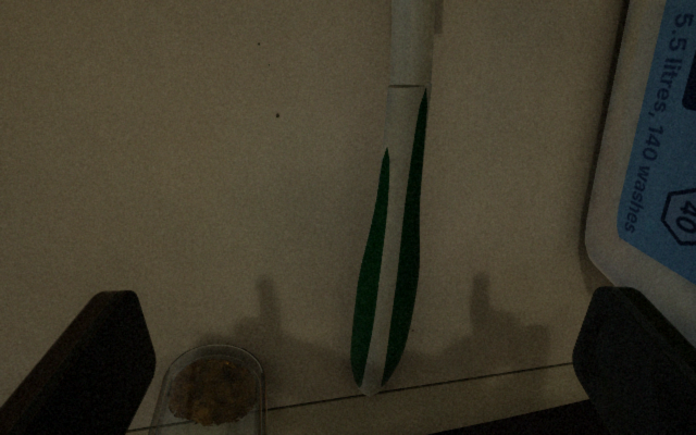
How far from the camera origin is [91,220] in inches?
6.31

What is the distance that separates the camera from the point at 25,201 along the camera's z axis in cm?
15.3

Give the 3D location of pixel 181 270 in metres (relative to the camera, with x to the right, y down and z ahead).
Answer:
(-0.070, 0.022, 0.176)

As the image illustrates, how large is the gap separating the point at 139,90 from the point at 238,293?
0.091 m

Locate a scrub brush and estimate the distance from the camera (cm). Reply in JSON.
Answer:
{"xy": [408, 106], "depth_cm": 11.3}

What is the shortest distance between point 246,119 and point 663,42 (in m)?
0.149

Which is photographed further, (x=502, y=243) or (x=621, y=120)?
(x=502, y=243)

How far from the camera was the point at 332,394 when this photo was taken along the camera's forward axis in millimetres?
219

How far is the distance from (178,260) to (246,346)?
53mm

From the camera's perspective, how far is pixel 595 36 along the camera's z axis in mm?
170

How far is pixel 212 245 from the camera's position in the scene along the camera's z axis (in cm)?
17.4

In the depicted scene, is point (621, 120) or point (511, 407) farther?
point (511, 407)

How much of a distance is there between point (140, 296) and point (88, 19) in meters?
0.106

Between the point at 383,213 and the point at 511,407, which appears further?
the point at 511,407

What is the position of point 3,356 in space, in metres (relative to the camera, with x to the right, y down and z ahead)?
(-0.145, 0.058, 0.176)

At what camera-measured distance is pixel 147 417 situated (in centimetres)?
20.1

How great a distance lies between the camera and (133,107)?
0.482 ft

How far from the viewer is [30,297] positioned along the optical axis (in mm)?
168
